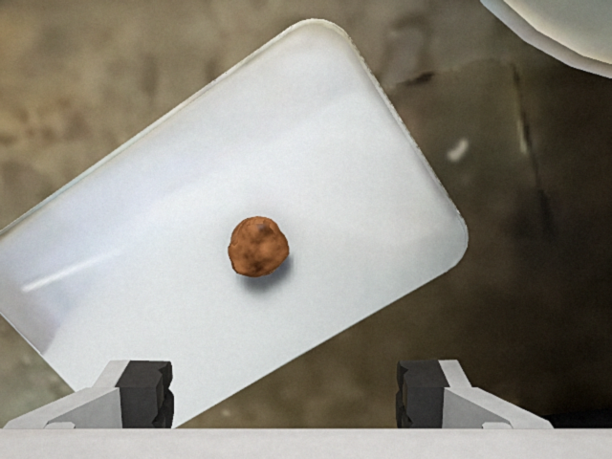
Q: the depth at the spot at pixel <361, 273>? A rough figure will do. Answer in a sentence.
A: The spot at pixel <361, 273> sits 29 cm from the camera.
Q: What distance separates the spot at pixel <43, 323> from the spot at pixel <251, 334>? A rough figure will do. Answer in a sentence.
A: The 3D distance between the spot at pixel <43, 323> and the spot at pixel <251, 334> comes to 9 cm.
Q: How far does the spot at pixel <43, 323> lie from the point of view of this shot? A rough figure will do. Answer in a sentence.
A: The estimated depth of the spot at pixel <43, 323> from the camera is 30 cm.
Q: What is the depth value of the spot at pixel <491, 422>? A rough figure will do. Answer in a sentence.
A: Seen from the camera, the spot at pixel <491, 422> lies at a depth of 13 cm.
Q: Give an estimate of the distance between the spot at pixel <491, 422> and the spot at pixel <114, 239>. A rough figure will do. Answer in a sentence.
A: The spot at pixel <114, 239> lies at a distance from the spot at pixel <491, 422> of about 20 cm.
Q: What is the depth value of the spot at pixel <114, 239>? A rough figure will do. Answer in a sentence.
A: Along the camera's viewing axis, the spot at pixel <114, 239> is 28 cm out.
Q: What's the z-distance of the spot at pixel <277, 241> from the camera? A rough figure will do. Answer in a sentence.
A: The distance between the lens and the spot at pixel <277, 241> is 27 cm.
